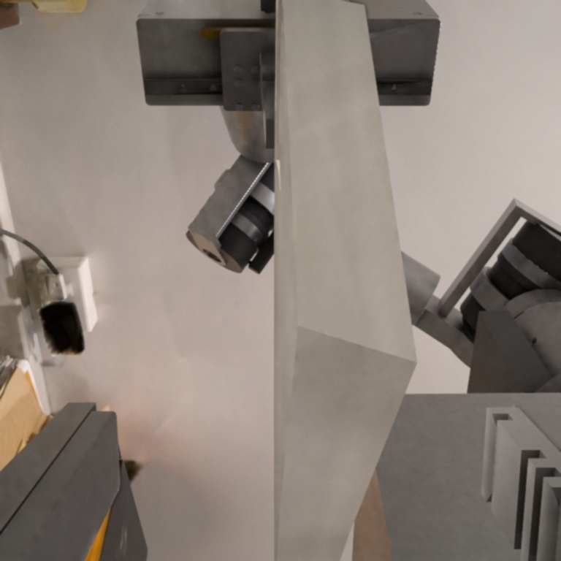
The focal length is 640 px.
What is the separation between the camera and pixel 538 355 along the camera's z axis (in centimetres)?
52.5

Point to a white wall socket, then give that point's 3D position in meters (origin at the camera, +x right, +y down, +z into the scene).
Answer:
(70, 294), at (-0.341, 0.022, 1.046)

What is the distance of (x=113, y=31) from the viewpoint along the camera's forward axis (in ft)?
2.968

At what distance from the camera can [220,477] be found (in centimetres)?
128.4

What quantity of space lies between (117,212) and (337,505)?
99.1 cm

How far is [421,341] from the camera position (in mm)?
1140

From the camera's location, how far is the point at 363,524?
40.0 centimetres

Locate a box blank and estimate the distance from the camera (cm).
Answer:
(341, 304), 5.2 cm

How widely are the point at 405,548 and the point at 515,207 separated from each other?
41.3 centimetres

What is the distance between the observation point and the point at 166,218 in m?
1.033

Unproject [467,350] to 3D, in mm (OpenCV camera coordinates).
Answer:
(191, 71, 656)

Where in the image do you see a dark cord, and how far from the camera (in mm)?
[50,266], 1005 mm

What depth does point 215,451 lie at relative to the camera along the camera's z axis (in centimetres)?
125.4

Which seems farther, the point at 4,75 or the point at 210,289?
the point at 210,289

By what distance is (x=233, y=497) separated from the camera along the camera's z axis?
130.9cm

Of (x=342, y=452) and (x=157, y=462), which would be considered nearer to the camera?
(x=342, y=452)

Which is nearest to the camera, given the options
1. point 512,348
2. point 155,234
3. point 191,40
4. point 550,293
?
point 191,40

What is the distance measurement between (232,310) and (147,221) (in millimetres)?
210

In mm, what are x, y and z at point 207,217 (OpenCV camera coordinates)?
(-74, -64, 651)

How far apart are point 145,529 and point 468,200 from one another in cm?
93.1
